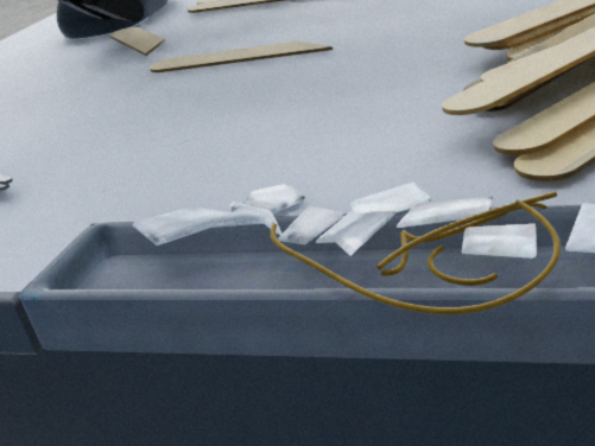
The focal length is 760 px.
proximity winner the loose rubber bands at pixel 492,212 vs point 481,53: the loose rubber bands at pixel 492,212
the cut wooden popsicle stick at pixel 143,42 distance to camera: 16.5 inches
estimated depth of point 268,210: 8.0 inches
